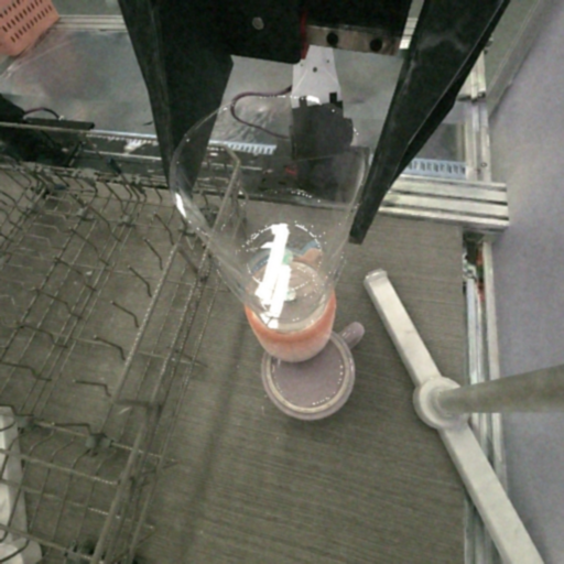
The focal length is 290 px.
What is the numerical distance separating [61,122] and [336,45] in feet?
2.609

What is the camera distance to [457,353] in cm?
39.6

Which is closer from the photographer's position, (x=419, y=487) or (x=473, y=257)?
(x=419, y=487)

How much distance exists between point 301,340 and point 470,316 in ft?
1.015

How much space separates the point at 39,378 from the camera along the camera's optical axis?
37.2 centimetres

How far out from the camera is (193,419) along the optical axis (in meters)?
0.391

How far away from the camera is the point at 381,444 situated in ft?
1.180

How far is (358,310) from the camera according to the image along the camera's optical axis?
1.420ft

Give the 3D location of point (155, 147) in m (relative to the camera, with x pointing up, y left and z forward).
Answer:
(0.280, 0.261, 0.610)

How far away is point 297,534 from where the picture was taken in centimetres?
33.1

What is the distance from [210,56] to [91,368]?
44.9cm

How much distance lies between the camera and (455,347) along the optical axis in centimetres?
39.9

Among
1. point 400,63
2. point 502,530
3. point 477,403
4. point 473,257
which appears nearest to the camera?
point 477,403

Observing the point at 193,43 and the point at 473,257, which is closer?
the point at 193,43

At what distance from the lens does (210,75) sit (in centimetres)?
13.7

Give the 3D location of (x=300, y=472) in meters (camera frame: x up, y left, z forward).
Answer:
(-0.229, -0.022, 0.355)

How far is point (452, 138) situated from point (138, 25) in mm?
612

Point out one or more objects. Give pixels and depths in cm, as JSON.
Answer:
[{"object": "salmon basket", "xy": [21, 43], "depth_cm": 82.7}, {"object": "grey wire dish rack", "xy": [75, 553], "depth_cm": 30.8}, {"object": "mauve cup", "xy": [322, 377], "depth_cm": 31.8}, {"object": "clear cup", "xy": [295, 182], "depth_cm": 17.4}]
